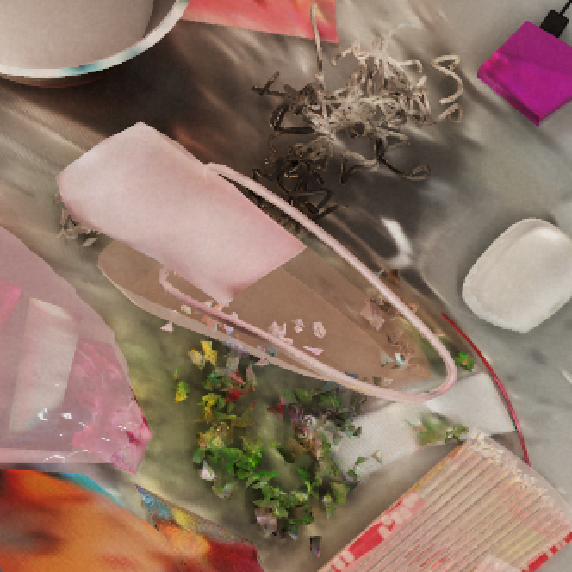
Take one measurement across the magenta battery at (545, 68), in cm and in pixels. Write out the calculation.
Physical size ≈ 7.5 cm
Endpoints: (514, 106), (566, 43)
Apparent size = sqrt((566 - 514)^2 + (106 - 43)^2) = 82 px
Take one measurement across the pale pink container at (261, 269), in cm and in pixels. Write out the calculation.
Physical size ≈ 13.7 cm
Endpoints: (215, 339), (300, 212)
Apparent size = sqrt((300 - 215)^2 + (339 - 212)^2) = 153 px
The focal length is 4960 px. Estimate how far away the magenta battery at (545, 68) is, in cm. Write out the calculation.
Depth = focal length * physical size / apparent size = 4960 * 7.5 / 82 = 453.7 cm
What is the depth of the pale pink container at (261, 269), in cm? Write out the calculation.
Depth = focal length * physical size / apparent size = 4960 * 13.7 / 153 = 444.1 cm
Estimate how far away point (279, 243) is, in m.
4.30
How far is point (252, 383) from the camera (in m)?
4.35
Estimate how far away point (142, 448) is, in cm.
431.9
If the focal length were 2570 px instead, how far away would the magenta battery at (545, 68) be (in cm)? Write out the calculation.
Depth = focal length * physical size / apparent size = 2570 * 7.5 / 82 = 235.1 cm
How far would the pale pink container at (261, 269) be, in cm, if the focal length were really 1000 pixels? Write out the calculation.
Depth = focal length * physical size / apparent size = 1000 * 13.7 / 153 = 89.5 cm
